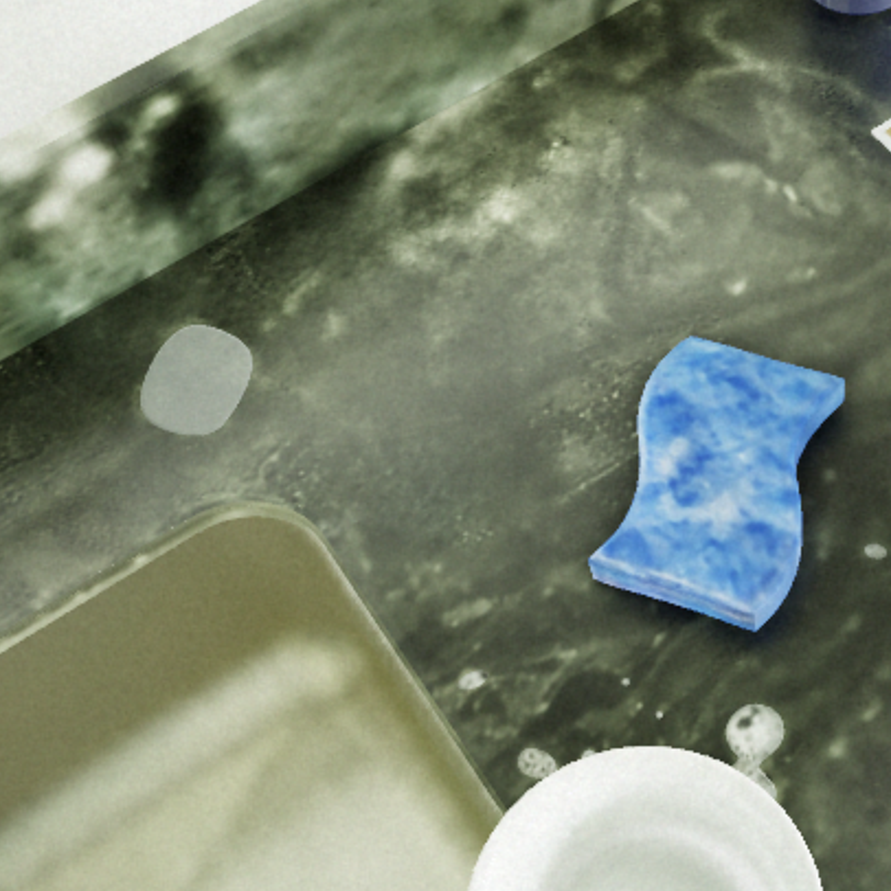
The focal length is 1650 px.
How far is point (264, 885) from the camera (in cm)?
74.9
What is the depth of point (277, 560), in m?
0.736
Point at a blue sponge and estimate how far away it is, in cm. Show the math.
Location: (692, 415)
Opposite edges: (641, 454), (800, 505)
Span in the image = √((800 - 641)² + (505 - 454)²) = 167 px
Actual span ≈ 6.7 cm
Depth = focal length × actual span / span in the image = 1650 × 6.7 / 167 = 66.2 cm
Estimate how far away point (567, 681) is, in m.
0.633
